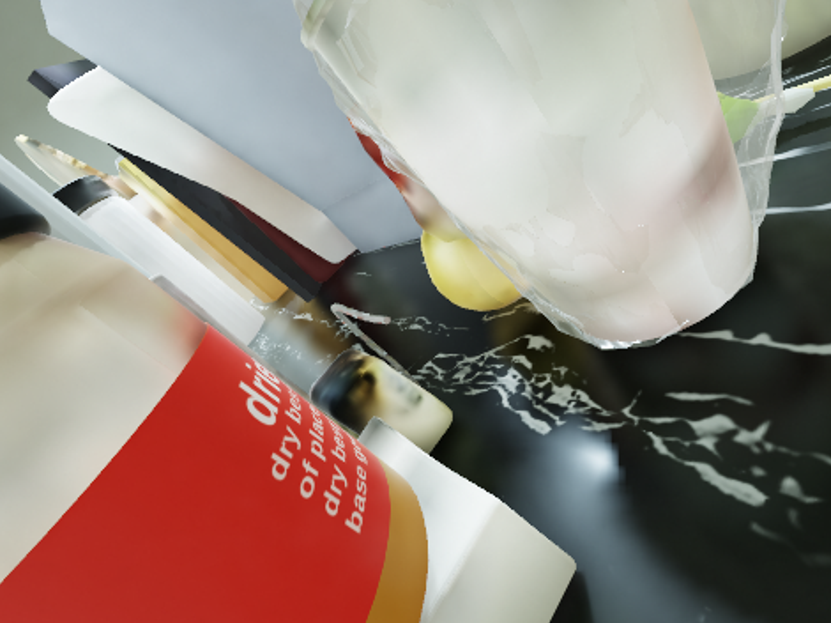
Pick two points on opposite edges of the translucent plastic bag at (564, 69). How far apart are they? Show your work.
Real span: about 11.5 cm
Edges: (318, 69), (781, 69)
Span in pixels = 781 - 318 = 463 px
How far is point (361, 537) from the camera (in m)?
0.08
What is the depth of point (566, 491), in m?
0.13
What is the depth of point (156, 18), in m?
0.27
